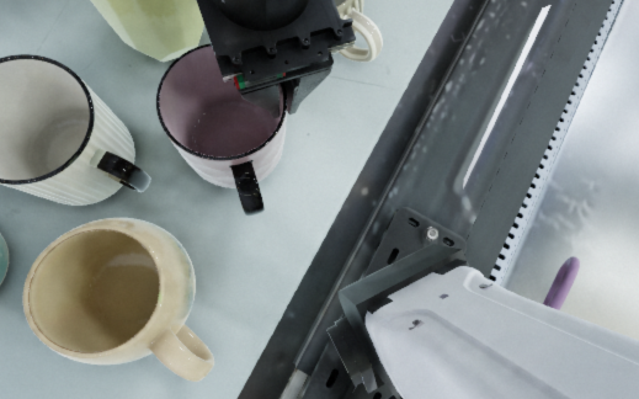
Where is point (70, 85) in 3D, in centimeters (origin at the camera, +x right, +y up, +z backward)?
(-18.4, 8.5, -34.2)

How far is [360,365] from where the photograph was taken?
244 millimetres

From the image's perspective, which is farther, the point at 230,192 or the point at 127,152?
the point at 230,192

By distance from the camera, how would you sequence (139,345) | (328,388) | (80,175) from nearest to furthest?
1. (139,345)
2. (80,175)
3. (328,388)

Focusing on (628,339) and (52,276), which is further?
(52,276)

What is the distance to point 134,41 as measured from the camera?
36.4cm

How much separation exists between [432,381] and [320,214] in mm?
241

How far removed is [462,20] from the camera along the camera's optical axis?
1.536 feet

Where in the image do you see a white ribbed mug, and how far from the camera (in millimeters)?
(25, 118), 363 millimeters

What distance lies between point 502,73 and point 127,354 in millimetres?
408

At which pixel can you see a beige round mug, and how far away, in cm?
(126,274), 37.2 cm

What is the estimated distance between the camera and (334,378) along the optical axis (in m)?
0.359

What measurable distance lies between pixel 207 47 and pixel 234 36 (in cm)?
8.6

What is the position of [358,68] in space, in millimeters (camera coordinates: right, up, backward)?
(38, 127, -429)

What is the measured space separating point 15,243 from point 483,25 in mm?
472

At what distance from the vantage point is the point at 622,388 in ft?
0.325

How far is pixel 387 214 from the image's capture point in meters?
0.403

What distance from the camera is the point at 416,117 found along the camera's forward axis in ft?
1.457

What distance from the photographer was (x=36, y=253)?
0.377m
